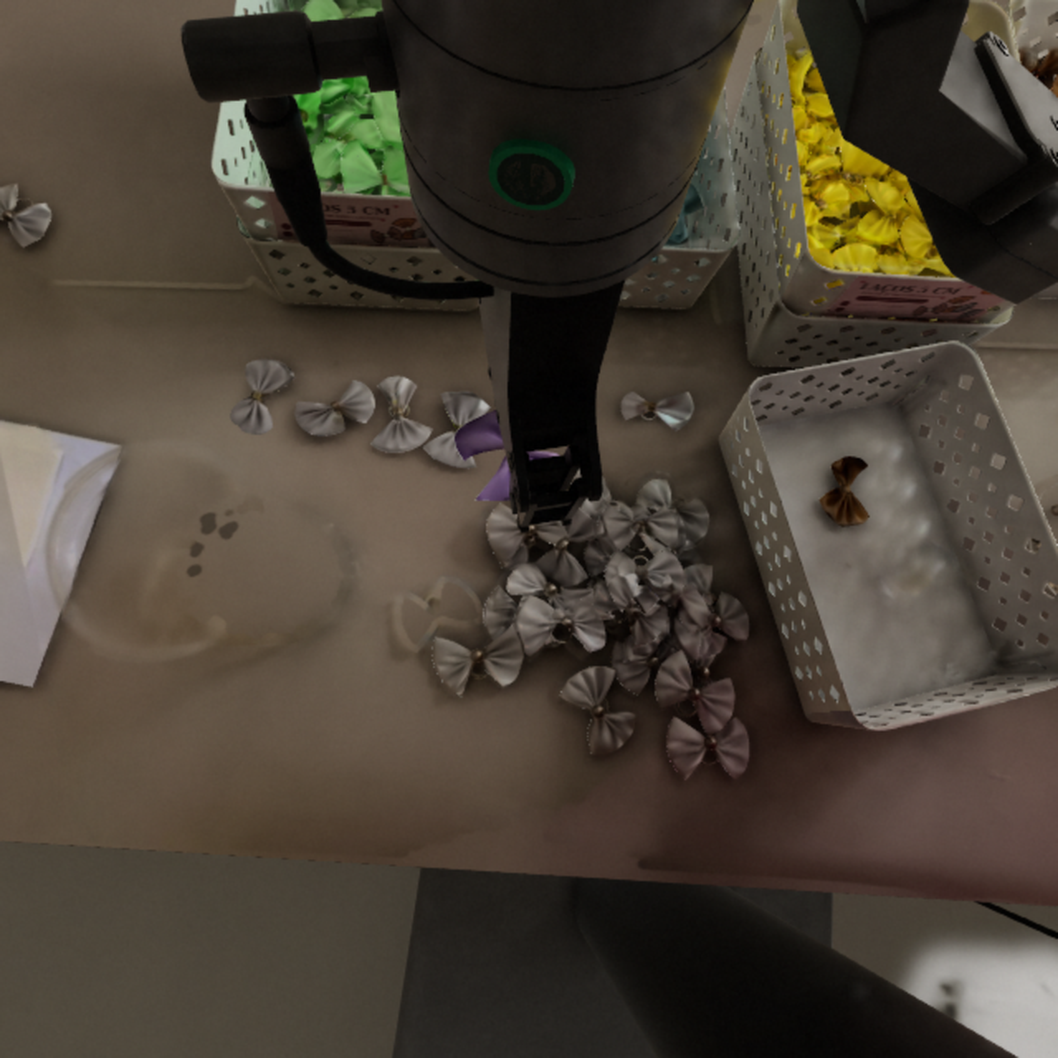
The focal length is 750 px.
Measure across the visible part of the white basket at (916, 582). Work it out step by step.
Physical size ≈ 14.2 cm
Opposite edges: (762, 578), (1034, 492)
Size in the image = √((1034 − 762)² + (578 − 492)²) = 285 px
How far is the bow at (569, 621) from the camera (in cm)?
39.2
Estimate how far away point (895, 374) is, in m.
0.419
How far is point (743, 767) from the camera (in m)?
0.390
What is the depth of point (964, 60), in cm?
14.6
